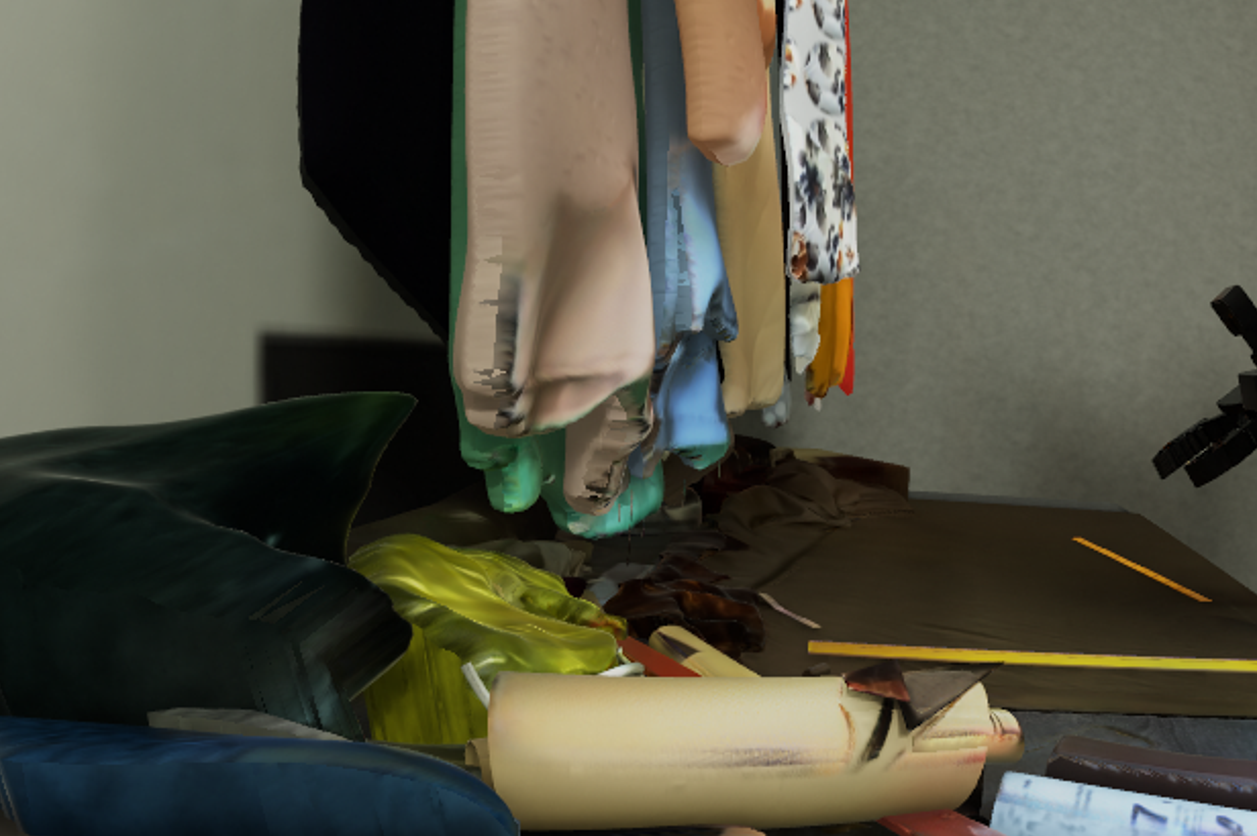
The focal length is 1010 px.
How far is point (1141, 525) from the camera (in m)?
1.458
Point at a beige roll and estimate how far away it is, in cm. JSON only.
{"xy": [535, 739], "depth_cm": 35.7}
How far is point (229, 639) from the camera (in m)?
0.382
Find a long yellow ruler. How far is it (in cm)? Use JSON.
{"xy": [1211, 663], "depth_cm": 66.7}
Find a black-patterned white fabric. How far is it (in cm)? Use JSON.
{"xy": [819, 170], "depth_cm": 105.3}
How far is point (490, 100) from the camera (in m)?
0.486
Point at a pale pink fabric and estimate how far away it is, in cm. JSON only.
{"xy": [582, 292], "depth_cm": 55.9}
